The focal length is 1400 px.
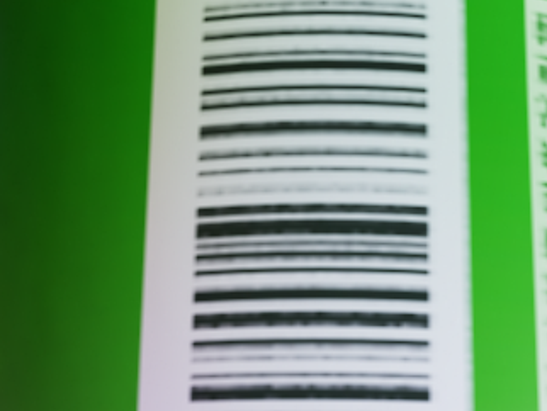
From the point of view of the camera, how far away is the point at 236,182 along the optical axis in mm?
79

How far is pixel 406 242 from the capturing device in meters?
0.077

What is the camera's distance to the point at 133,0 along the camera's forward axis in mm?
85

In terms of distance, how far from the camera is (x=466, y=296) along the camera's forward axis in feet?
0.251

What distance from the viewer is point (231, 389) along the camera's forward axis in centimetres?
7.5

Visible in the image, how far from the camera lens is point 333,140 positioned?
0.079m

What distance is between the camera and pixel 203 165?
0.080 metres

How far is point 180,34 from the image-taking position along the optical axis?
83 millimetres

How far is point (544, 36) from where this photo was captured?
0.084m
